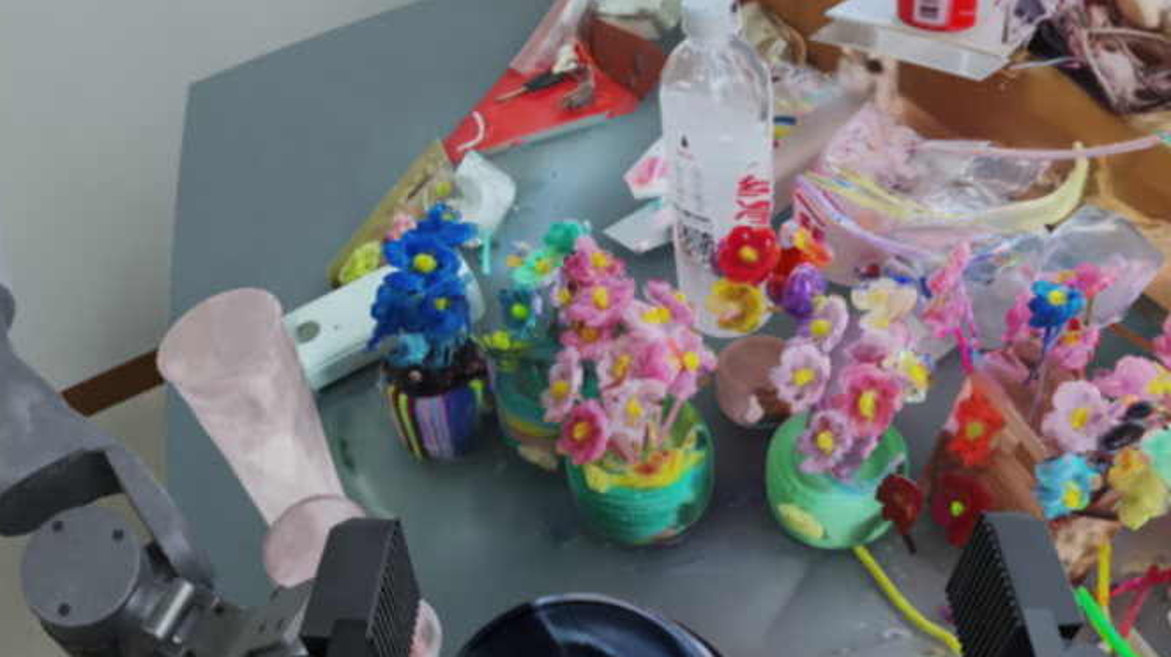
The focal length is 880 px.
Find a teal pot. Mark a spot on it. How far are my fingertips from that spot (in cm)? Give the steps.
Where the fingertips would meet: pixel (691, 544), depth ~ 11.1 cm
Teal pot: pixel (631, 433), depth ~ 42.1 cm
Forward = object depth - fingertip depth = 42.1 - 11.1 = 31.0 cm
Right of the fingertips ~ -0.8 cm
Down from the fingertips ~ -0.5 cm
Total distance = sqrt(forward**2 + right**2 + down**2) = sqrt(31.0**2 + (-0.8)**2 + (-0.5)**2) = 31.0 cm
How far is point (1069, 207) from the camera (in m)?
0.451
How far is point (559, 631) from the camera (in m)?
0.232
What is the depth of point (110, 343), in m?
1.714
